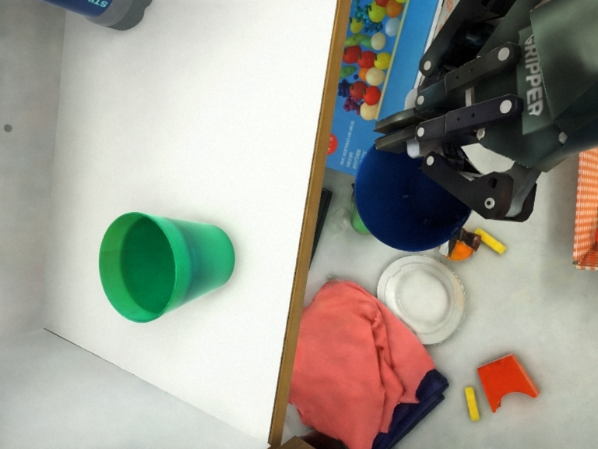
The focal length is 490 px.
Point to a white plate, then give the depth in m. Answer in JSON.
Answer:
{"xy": [425, 313], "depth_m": 0.845}

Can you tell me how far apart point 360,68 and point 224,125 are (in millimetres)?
368

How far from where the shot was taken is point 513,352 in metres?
0.78

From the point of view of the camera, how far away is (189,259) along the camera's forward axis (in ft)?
1.12

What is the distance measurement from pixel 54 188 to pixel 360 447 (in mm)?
668

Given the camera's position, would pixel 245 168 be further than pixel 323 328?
No

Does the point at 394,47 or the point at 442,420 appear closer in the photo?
the point at 394,47

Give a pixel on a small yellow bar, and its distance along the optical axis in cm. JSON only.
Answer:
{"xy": [491, 242], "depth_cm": 77.7}

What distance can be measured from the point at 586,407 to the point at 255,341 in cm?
59.7

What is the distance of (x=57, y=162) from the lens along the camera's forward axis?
1.703 ft

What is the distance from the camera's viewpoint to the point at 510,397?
0.78 meters

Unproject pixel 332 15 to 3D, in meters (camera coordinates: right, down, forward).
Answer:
(0.024, -0.148, 0.348)

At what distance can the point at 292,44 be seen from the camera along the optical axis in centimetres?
36.6

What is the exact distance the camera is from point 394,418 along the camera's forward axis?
0.87 meters

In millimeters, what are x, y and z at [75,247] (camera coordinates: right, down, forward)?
(-231, 24, 509)

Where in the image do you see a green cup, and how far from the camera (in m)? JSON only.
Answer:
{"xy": [156, 277], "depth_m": 0.399}

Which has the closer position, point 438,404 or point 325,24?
point 325,24

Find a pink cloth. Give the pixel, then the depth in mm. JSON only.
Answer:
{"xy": [340, 395], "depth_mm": 878}

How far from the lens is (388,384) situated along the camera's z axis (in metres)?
0.85

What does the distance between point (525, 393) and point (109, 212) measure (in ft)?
2.11

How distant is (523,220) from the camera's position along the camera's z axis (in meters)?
0.25
